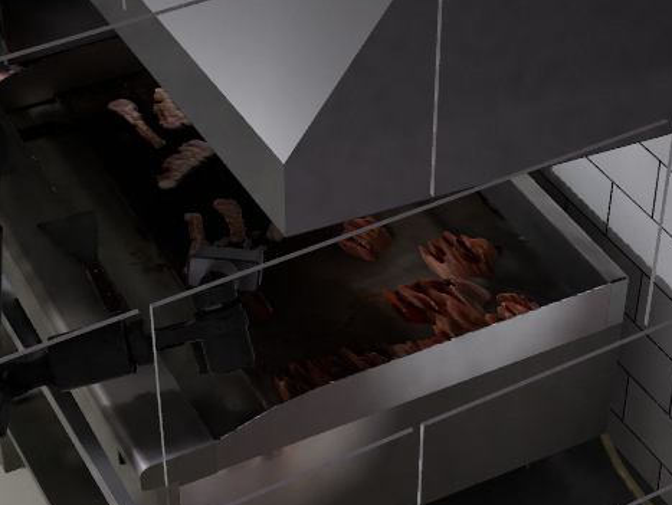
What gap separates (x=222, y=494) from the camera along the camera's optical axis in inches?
90.21

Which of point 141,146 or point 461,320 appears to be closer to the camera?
point 461,320

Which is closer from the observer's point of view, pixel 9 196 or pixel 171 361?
pixel 171 361

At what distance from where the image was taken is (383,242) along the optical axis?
8.507 ft

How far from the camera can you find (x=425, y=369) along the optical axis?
91.96 inches

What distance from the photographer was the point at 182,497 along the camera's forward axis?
2258 mm

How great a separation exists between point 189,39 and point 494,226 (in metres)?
1.257

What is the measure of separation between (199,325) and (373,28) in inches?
35.81

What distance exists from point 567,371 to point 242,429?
0.513 metres

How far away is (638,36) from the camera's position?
1399mm

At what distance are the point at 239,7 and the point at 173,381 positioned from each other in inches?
38.46

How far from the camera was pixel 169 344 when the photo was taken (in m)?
2.178

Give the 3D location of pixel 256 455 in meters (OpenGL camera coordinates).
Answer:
(-0.102, -0.261, -2.278)

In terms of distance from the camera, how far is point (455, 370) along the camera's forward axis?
93.20 inches

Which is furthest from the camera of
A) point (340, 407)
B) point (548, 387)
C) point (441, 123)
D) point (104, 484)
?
point (104, 484)

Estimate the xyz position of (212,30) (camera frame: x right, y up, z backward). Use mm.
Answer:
(-100, 178, -1422)

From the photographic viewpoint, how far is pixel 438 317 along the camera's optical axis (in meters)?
2.454
